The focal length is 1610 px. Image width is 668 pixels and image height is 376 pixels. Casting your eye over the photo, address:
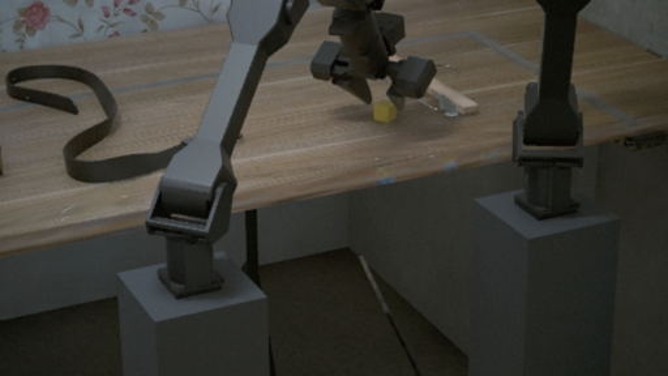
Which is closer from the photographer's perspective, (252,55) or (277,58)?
(252,55)

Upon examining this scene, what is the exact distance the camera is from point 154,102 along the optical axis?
8.207ft

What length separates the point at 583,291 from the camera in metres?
2.110

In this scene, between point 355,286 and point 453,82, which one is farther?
point 355,286

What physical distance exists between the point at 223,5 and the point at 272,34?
3.091 ft

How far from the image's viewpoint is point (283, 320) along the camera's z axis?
3674mm

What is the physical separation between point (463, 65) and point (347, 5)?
483mm

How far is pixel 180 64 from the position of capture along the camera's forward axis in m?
2.666

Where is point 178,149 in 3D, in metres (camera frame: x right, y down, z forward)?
(-0.223, -0.055, 2.297)

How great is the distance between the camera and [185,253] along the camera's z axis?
187.4 cm

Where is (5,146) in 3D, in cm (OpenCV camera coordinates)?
(-47.7, -6.0, 233.7)

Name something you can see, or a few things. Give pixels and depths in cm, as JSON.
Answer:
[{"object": "wooden bar", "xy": [449, 98], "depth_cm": 246.1}, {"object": "dark belt", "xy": [129, 161], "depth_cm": 222.1}]

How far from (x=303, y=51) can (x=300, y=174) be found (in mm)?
534

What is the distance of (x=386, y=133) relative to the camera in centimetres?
237.1

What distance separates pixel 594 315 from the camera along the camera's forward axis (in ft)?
6.999

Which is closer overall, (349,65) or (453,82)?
(349,65)

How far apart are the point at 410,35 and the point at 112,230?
2.824ft

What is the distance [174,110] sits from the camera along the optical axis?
246.9 cm
